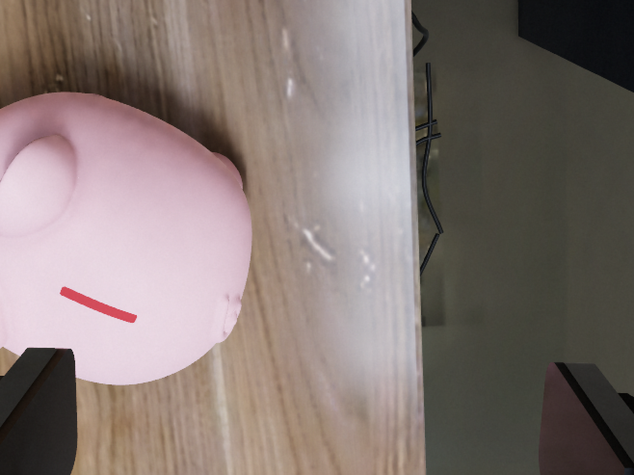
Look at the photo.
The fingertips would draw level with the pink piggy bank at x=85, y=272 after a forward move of 18.8 centimeters.
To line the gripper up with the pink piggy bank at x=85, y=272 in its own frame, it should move 8.8 centimeters to the left and 3.6 centimeters down.
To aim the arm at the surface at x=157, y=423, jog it 8.6 centimeters to the left and 16.3 centimeters down.
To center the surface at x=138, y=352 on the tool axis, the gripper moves 7.1 centimeters to the left and 7.4 centimeters down.
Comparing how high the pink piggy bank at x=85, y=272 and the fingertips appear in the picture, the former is higher.
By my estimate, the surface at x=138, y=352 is 36.5 centimeters from the camera.
